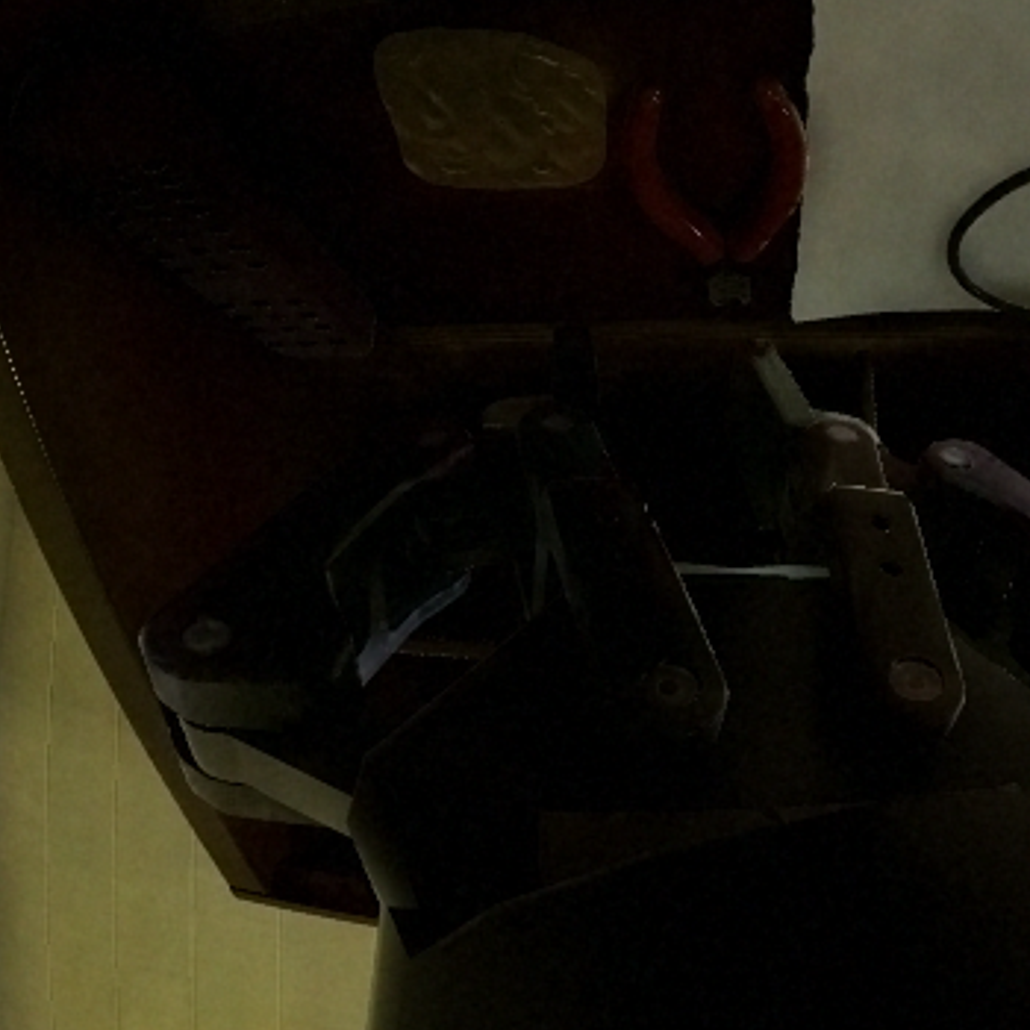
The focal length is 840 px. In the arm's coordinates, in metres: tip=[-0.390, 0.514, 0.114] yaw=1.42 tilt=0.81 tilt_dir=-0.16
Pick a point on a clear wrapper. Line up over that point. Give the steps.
Clear wrapper: at (484, 80)
Spot straight below the gripper: (651, 120)
Gap right in the picture ≈ -0.039 m
Gap up in the picture ≈ 0.005 m
Picture right, in the arm's axes = (cos(yaw), sin(yaw)) = (cos(1.42), sin(1.42)) = (0.150, 0.989)
Picture up, in the arm's axes = (-sin(yaw), cos(yaw)) = (-0.989, 0.150)
Move = gap right × picture right + gap up × picture up = -0.039 × (0.150, 0.989) + 0.005 × (-0.989, 0.150) = (-0.011, -0.038) m
Goal = tip + move = (-0.390, 0.514) + (-0.011, -0.038) = (-0.401, 0.476) m
Distance to move = √((-0.011)² + (-0.038)²) = 0.040 m
Lined up before moving (within 0.02 m)? 0.040 ≥ 0.02, so no
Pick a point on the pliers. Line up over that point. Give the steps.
Pliers: at (766, 86)
Spot straight below the gripper: (651, 120)
Gap right in the picture ≈ 0.025 m
Gap up in the picture ≈ 0.015 m
Picture right, in the arm's axes = (cos(yaw), sin(yaw)) = (cos(1.42), sin(1.42)) = (0.150, 0.989)
Picture up, in the arm's axes = (-sin(yaw), cos(yaw)) = (-0.989, 0.150)
Move = gap right × picture right + gap up × picture up = 0.025 × (0.150, 0.989) + 0.015 × (-0.989, 0.150) = (-0.011, 0.027) m
Goal = tip + move = (-0.390, 0.514) + (-0.011, 0.027) = (-0.401, 0.541) m
Distance to move = √((-0.011)² + 0.027²) = 0.029 m
Lined up before moving (within 0.02 m)? 0.029 ≥ 0.02, so no
